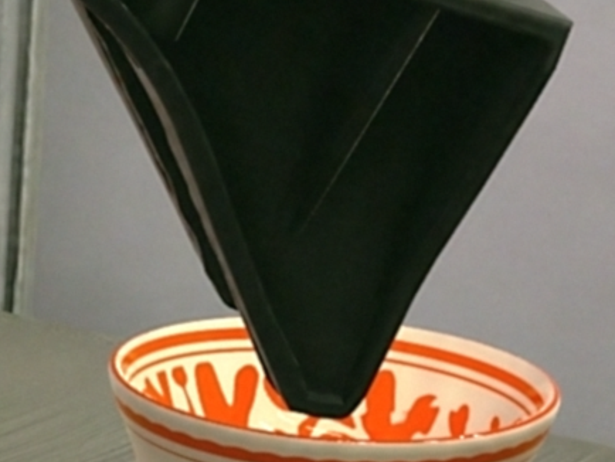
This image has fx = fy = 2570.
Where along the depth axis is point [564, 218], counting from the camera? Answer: 0.871 m.
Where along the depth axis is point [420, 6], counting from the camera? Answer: 0.377 m.
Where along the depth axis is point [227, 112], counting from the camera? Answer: 0.391 m.
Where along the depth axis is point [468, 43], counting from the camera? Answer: 0.399 m.
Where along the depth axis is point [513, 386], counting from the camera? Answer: 0.683 m.
